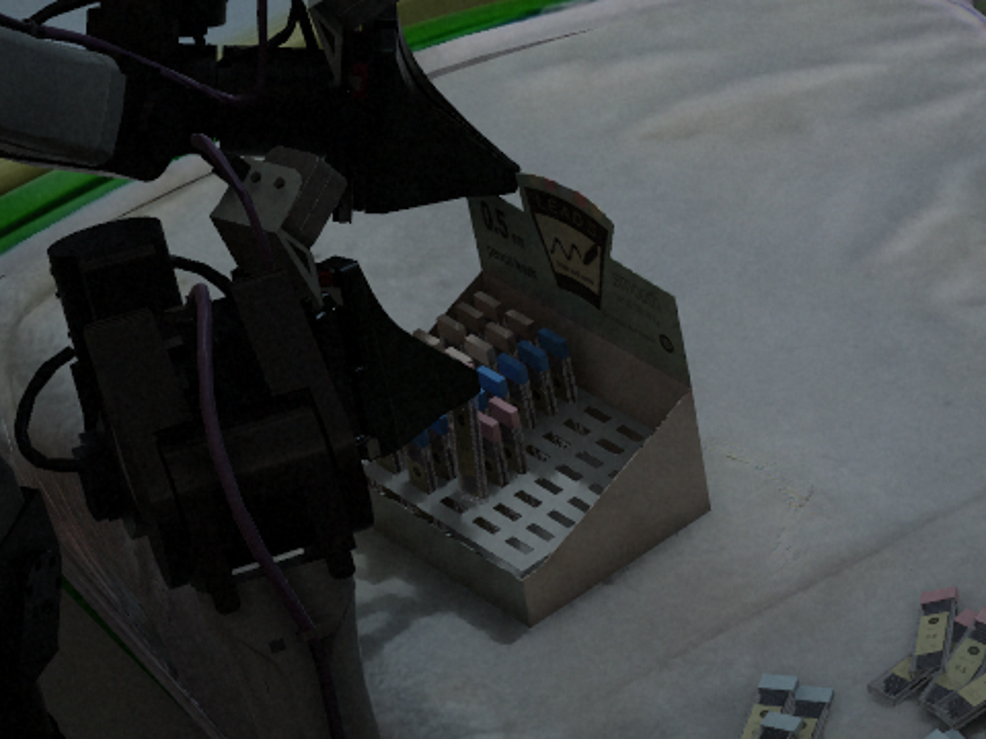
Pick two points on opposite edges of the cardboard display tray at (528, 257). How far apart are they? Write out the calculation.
Actual size ≈ 18.5 cm
Edges: (489, 603), (624, 265)
Size in the image = √((624 - 489)² + (603 - 265)²) = 364 px
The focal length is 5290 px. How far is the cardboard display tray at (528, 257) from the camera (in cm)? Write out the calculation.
Distance = focal length × actual size / size in the image = 5290 × 18.5 / 364 = 268.9 cm
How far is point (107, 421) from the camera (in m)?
2.46
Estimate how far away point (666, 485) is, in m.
2.70
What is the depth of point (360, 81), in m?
2.67
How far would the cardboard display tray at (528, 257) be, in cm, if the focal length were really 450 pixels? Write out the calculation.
Distance = focal length × actual size / size in the image = 450 × 18.5 / 364 = 22.9 cm
